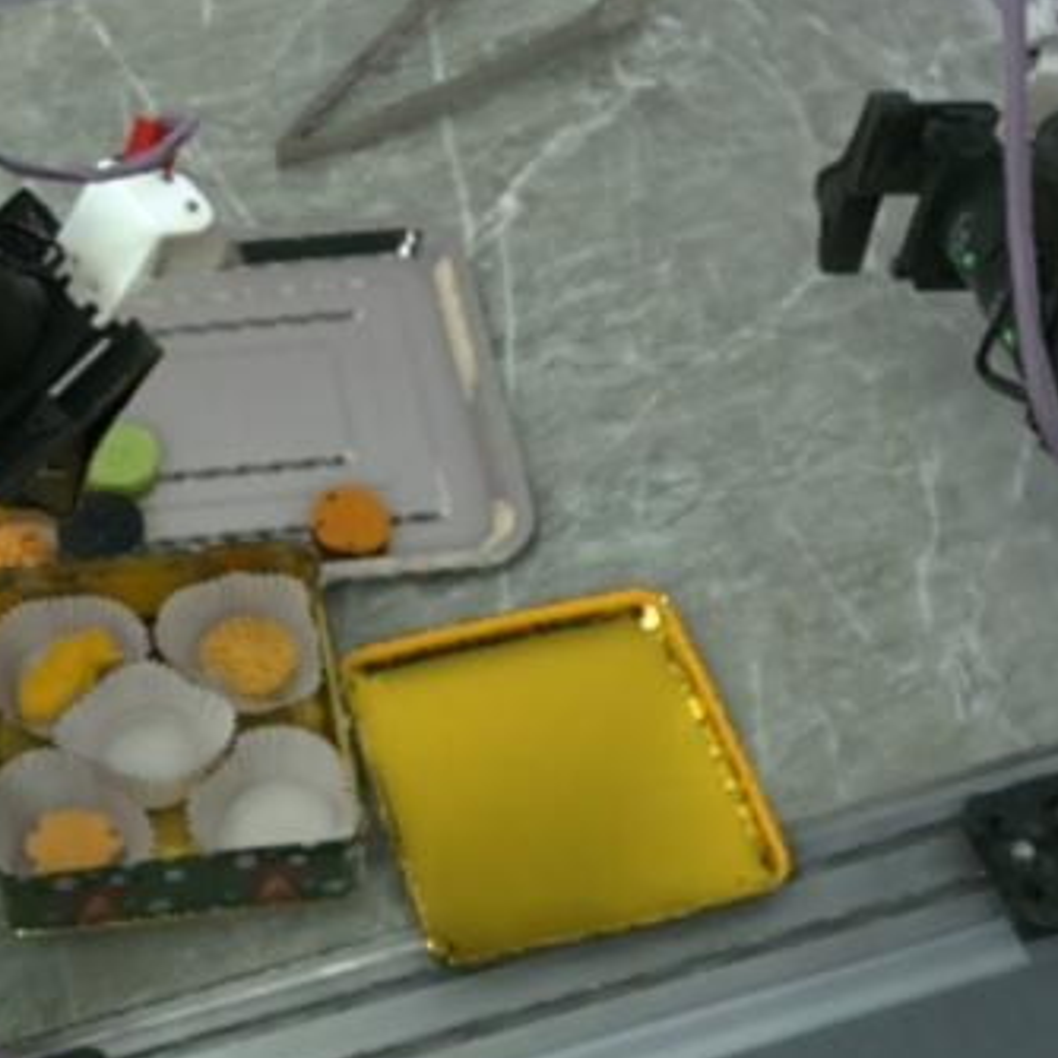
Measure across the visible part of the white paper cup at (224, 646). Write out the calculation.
Real size ≈ 7.7 cm
Edge pixels: (168, 661), (316, 624)
Size in the image = √((316 - 168)² + (661 - 624)²) = 153 px
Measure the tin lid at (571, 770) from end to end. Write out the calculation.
Real size ≈ 18.0 cm
Edge pixels: (380, 819), (731, 731)
Size in the image = √((731 - 380)² + (819 - 731)²) = 362 px
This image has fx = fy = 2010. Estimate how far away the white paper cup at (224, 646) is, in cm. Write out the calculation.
Distance from the camera = focal length × real size / size in the image = 2010 × 7.7 / 153 = 101.2 cm
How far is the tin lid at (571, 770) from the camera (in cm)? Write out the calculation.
Distance from the camera = focal length × real size / size in the image = 2010 × 18.0 / 362 = 99.9 cm
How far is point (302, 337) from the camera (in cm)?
114.6
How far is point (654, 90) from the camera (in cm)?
127.8
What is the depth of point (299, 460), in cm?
109.0
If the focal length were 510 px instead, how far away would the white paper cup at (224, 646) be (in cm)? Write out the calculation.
Distance from the camera = focal length × real size / size in the image = 510 × 7.7 / 153 = 25.7 cm
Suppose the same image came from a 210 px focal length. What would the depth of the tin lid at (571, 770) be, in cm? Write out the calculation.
Distance from the camera = focal length × real size / size in the image = 210 × 18.0 / 362 = 10.4 cm
